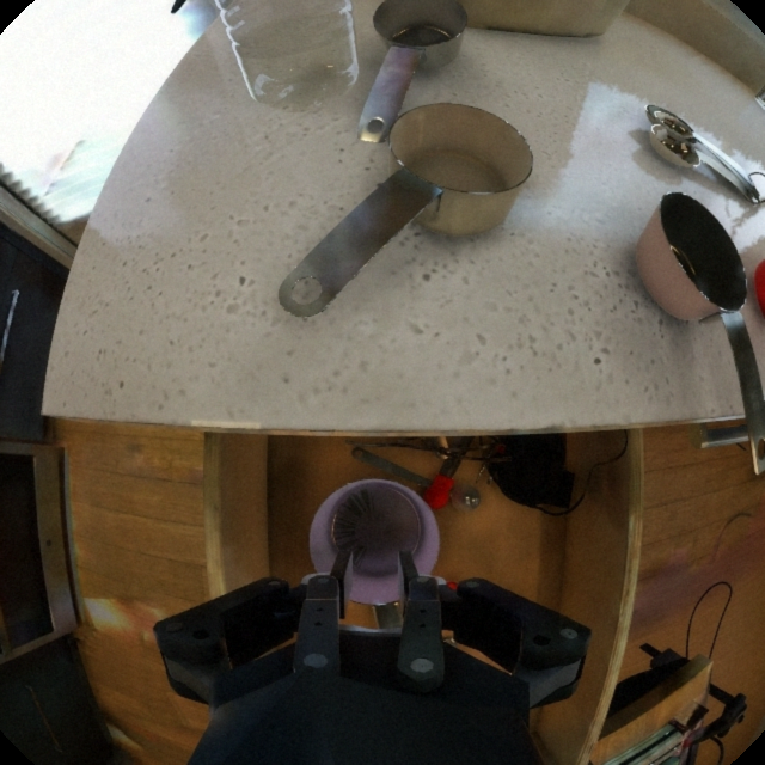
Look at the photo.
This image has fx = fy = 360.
the small red measuring spoon seen at x=441, y=488 sideways correction	4.7 cm right
finger alignment to the spot at pixel x=286, y=571	7.2 cm left, then 4.4 cm down
the spot at pixel x=500, y=521 horizontal side vs hand	right
Tool tip up/down in camera frame to the small red measuring spoon seen at x=441, y=488	up
fingertips → the spot at pixel x=391, y=617	6.9 cm
end effector to the small red measuring spoon seen at x=441, y=488 axial	8.2 cm
the spot at pixel x=286, y=571 distance along gripper axis	8.3 cm
the spot at pixel x=500, y=521 along-axis distance ahead of gripper	8.8 cm
